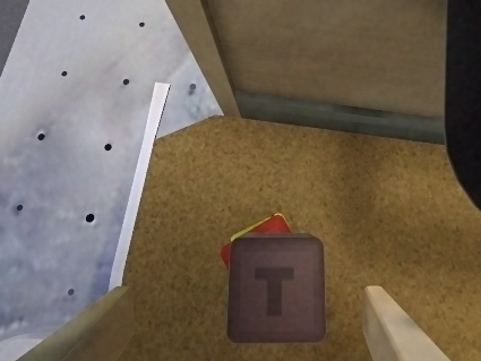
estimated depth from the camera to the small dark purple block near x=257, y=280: 10cm
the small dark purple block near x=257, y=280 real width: 3cm
